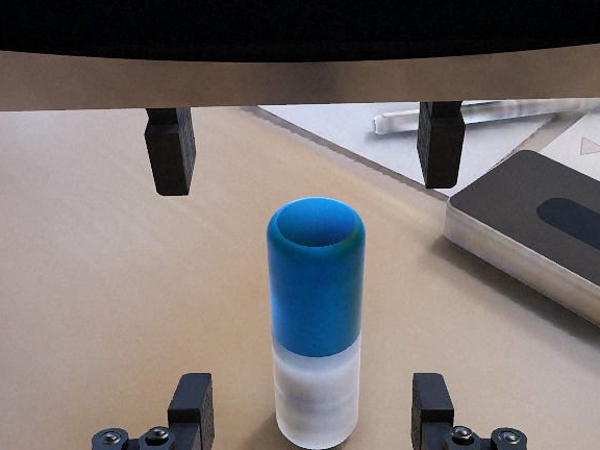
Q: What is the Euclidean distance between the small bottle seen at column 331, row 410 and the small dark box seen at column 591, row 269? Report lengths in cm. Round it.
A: about 11 cm
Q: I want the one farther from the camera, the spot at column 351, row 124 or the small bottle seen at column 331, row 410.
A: the spot at column 351, row 124
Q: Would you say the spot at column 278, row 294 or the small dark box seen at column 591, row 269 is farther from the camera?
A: the small dark box seen at column 591, row 269
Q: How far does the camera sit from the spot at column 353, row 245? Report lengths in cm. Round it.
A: about 19 cm
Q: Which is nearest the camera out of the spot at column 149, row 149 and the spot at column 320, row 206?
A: the spot at column 149, row 149
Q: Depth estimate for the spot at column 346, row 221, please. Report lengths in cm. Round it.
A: about 20 cm
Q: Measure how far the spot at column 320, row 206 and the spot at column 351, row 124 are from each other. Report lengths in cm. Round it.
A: about 19 cm
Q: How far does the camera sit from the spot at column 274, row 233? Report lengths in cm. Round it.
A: about 20 cm
